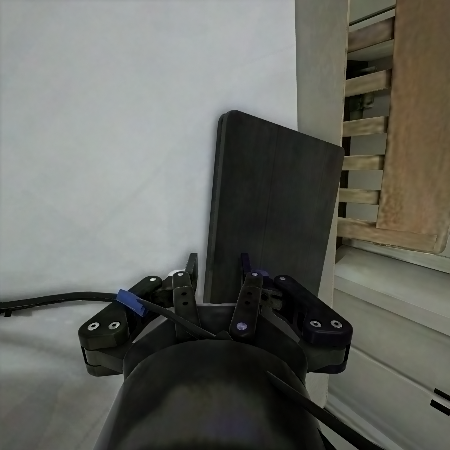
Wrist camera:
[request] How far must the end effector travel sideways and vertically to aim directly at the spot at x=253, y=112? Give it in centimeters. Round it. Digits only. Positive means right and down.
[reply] +3, -13
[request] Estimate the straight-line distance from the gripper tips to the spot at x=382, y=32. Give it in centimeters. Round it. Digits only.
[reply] 39
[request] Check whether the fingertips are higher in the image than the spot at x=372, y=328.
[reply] yes
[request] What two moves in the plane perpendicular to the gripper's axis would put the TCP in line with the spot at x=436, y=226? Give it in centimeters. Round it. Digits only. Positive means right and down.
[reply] +35, +2
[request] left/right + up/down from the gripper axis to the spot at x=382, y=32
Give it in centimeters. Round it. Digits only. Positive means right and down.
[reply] +22, -25
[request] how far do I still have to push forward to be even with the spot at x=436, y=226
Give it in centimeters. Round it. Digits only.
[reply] 17
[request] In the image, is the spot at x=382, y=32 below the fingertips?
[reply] no
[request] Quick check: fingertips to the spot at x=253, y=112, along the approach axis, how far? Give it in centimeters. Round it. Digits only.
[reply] 5
